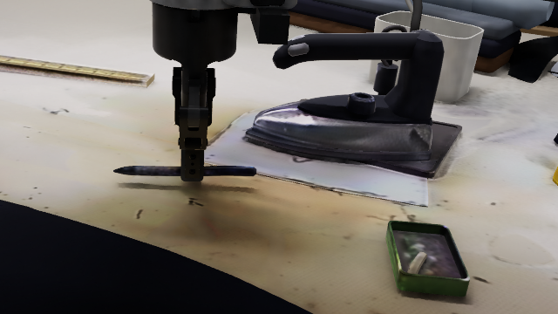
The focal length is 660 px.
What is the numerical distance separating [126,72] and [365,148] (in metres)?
0.38

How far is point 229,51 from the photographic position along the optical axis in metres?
0.57

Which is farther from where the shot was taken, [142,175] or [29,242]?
[142,175]

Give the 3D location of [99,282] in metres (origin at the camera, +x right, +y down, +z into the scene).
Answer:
(-0.135, 0.095, 0.496)

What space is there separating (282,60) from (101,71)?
1.035ft

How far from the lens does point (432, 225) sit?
1.943 feet

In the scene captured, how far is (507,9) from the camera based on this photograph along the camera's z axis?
1.10m

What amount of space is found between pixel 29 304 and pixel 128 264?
82mm

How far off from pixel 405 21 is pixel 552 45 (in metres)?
0.32

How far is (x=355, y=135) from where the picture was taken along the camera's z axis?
72.5 centimetres

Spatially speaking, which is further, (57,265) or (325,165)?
(325,165)

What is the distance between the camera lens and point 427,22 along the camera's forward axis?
103.6 cm

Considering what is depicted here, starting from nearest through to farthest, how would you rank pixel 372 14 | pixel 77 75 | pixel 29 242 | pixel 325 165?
1. pixel 29 242
2. pixel 325 165
3. pixel 77 75
4. pixel 372 14

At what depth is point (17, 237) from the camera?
1.768ft

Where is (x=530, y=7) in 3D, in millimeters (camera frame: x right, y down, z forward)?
(415, -247, 1083)

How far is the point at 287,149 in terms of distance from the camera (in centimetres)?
75.1

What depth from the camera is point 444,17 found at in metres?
1.12
